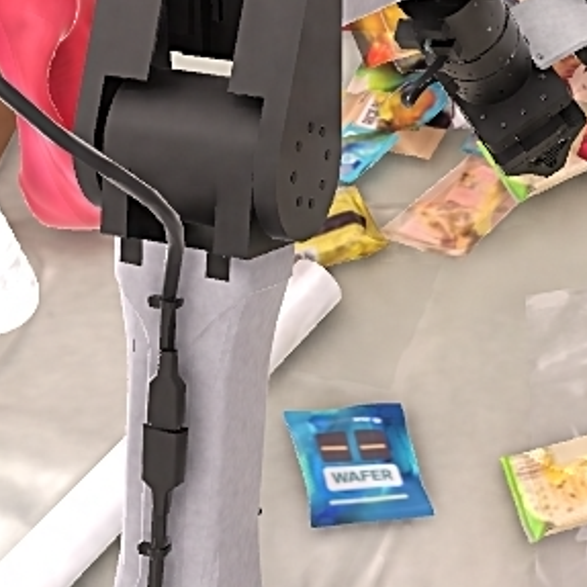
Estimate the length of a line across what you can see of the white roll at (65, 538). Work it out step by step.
Actual span ~ 3.9 cm
Endpoints: (45, 518), (91, 564)
Span in pixels = sqrt((91 - 45)**2 + (564 - 518)**2) = 65 px
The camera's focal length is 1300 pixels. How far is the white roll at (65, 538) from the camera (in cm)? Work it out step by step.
Depth = focal length * actual span / span in pixels = 1300 * 3.9 / 65 = 78.0 cm
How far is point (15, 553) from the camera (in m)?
0.770
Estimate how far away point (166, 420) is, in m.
0.525
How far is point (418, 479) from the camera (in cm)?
80.9
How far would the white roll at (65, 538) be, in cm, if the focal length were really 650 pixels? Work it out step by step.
Depth = focal length * actual span / span in pixels = 650 * 3.9 / 65 = 39.0 cm
